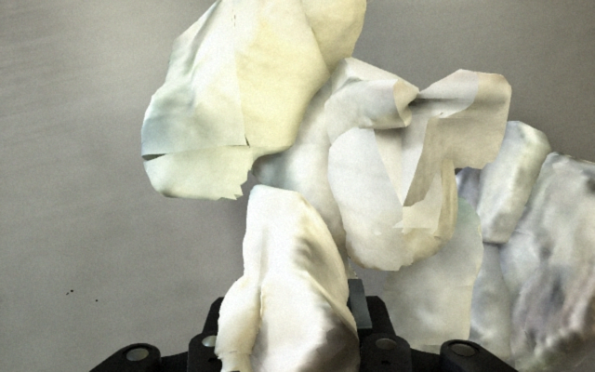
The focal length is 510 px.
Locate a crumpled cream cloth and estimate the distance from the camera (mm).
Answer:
(327,109), 175 mm

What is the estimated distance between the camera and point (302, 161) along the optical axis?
18.4 centimetres

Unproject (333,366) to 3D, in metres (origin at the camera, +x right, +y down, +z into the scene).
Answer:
(0.008, 0.042, 0.120)

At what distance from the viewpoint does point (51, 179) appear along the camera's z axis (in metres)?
0.314

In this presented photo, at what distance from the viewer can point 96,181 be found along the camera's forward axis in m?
0.318

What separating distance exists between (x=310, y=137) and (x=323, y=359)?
0.291ft

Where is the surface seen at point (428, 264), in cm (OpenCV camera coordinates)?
(4.5, 2.7, 17.7)

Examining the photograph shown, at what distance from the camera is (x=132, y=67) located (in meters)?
0.316

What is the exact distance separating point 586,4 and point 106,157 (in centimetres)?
34.1

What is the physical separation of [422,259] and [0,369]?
0.290m

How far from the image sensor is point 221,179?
17.5cm

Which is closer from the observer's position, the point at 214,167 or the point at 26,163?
the point at 214,167

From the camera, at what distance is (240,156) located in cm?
17.9

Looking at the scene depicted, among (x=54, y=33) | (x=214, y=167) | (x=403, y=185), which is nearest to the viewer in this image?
(x=403, y=185)

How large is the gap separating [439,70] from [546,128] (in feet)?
0.293

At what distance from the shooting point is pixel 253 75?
179 millimetres

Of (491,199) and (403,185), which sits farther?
(491,199)

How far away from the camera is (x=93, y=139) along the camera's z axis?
0.316 m
